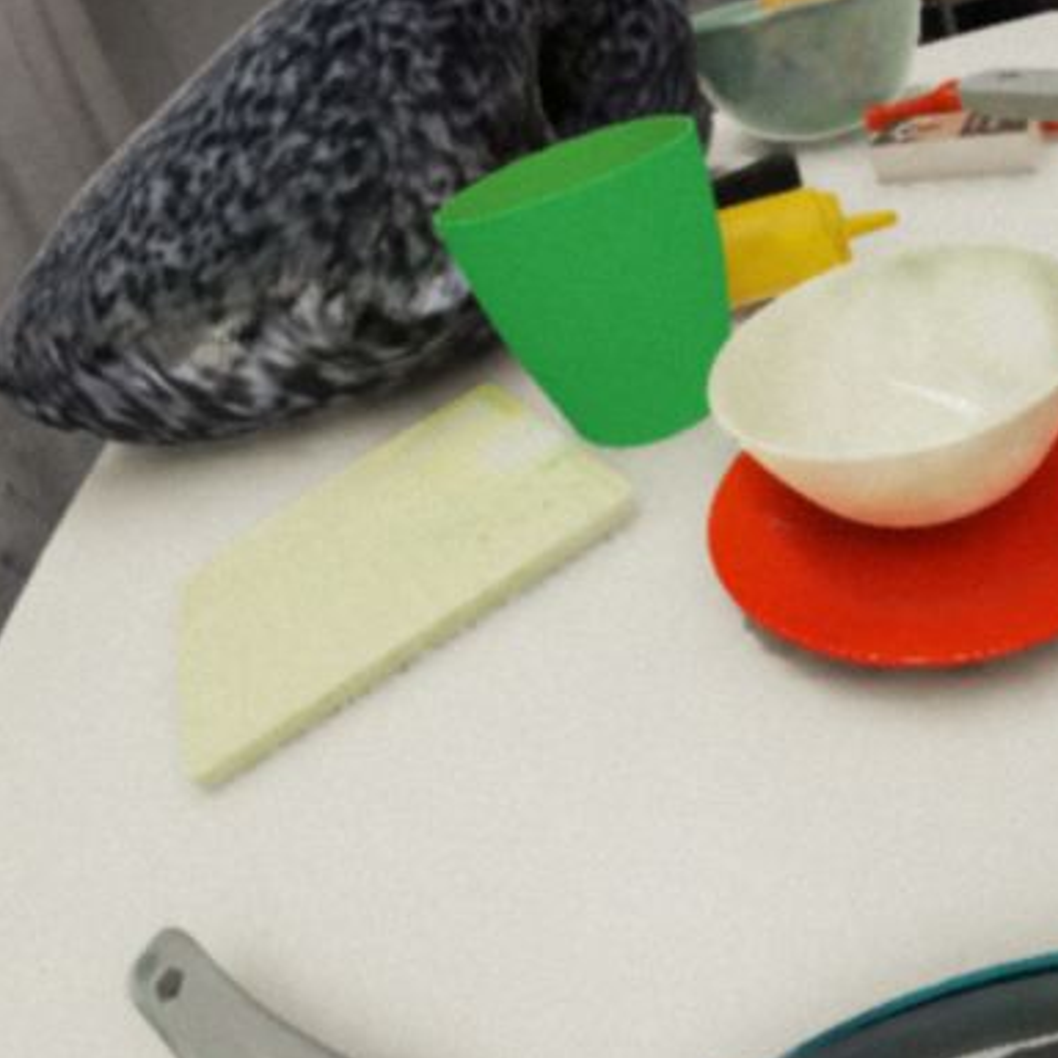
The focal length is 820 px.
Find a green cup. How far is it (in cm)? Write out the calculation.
Position in the image: (637, 307)
Endpoints: (504, 344), (721, 235)
Size in pixels = sqrt((721 - 504)**2 + (344 - 235)**2) = 243 px
Physical size ~ 6.6 cm
Distance from the camera = focal length * physical size / size in pixels = 820 * 6.6 / 243 = 22.3 cm
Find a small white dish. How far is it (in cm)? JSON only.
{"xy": [962, 362], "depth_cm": 18.7}
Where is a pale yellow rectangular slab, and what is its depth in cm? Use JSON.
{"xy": [257, 646], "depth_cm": 20.7}
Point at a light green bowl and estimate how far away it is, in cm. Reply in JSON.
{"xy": [803, 84], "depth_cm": 40.8}
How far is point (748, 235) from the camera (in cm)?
27.0
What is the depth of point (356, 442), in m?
0.314
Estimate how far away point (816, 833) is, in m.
0.123
